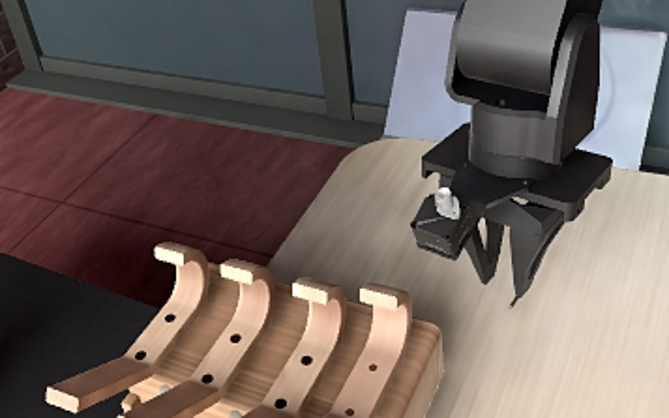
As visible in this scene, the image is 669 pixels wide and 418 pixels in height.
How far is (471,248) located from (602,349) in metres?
0.139

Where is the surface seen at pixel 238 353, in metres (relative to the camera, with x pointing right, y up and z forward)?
(-0.065, -0.097, 0.552)

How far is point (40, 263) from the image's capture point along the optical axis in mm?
1473

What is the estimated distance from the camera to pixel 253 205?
1.548 meters

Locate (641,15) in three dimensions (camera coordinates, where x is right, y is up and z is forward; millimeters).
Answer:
(497, 315, 1360)

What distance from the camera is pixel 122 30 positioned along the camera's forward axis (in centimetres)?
187.2

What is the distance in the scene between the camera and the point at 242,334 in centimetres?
56.5

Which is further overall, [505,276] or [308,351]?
[505,276]

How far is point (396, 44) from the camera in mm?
1585

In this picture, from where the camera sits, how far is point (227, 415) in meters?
0.537

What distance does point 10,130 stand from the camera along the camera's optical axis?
186.1cm

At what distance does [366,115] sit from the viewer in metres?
1.704

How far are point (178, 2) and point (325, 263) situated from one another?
47.13 inches

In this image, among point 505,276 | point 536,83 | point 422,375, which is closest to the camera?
point 536,83

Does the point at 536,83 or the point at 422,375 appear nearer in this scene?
the point at 536,83

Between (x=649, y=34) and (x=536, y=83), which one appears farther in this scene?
(x=649, y=34)

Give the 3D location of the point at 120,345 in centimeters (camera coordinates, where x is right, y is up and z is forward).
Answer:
(-25.2, -16.2, 95.4)

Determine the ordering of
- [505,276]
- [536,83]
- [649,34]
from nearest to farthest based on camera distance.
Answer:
[536,83]
[505,276]
[649,34]

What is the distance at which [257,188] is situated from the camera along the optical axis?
1588 mm

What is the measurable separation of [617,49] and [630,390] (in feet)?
3.023

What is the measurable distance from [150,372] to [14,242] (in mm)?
1095

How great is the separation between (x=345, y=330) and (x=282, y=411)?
84mm

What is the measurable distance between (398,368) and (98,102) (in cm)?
154.2
